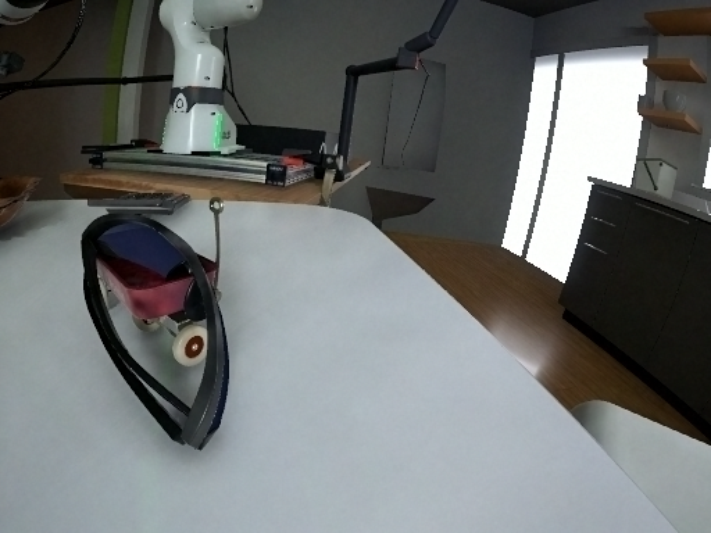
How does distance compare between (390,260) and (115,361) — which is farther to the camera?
(390,260)

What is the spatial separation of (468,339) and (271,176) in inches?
19.73

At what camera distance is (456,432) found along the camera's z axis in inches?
5.42

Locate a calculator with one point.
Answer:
[154, 203]

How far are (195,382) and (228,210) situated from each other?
359 millimetres

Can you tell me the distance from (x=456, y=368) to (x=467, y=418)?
0.132ft

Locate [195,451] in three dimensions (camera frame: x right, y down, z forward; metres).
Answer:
(-0.059, 0.068, 0.110)

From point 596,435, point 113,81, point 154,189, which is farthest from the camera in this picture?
point 113,81

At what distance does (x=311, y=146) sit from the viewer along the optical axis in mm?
961

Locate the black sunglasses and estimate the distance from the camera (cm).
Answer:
[197, 304], 14.9 cm

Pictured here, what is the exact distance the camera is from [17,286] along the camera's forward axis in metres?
0.184

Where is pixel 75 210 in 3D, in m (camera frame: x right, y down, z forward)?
(-0.398, -0.080, 0.393)

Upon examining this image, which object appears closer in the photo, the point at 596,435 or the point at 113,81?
the point at 596,435

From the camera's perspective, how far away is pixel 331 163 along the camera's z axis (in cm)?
61.1

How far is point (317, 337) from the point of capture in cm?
19.8

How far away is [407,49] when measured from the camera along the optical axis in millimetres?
470

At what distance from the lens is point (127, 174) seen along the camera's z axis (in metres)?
0.643

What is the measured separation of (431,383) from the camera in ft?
0.556

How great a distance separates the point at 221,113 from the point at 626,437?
3.002 ft
